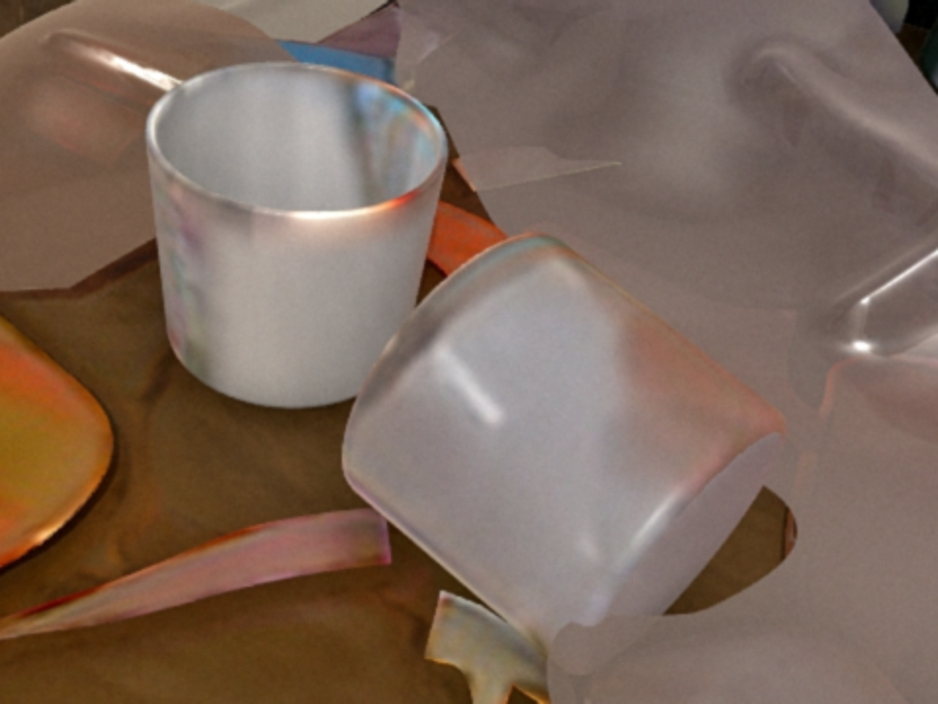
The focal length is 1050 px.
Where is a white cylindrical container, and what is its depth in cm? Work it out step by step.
Pixel: (262, 196)
Endpoints: (296, 62), (296, 408)
Size in the image = 408 − 62 = 346 px
Actual size ≈ 5.6 cm
Depth = focal length × actual size ÷ size in the image = 1050 × 5.6 ÷ 346 = 17.0 cm
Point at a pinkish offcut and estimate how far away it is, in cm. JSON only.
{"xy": [196, 573], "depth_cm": 13.5}
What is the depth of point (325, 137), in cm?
17.5
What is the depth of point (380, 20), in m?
0.266
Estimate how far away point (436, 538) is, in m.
0.125
